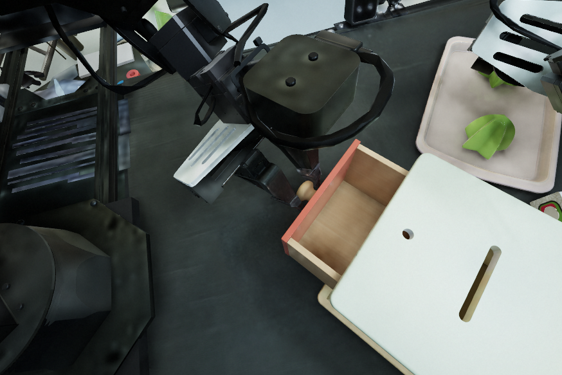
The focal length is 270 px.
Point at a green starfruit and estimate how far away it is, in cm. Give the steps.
Position in the image: (487, 141)
Endpoints: (477, 118), (496, 150)
Apparent size = √((496 − 477)² + (150 − 118)²) = 37 px
Real size ≈ 4.4 cm
Distance = focal length × real size ÷ apparent size = 270 × 4.4 ÷ 37 = 32.1 cm
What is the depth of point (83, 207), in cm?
31.3
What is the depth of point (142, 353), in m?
0.25
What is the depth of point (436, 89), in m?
0.36
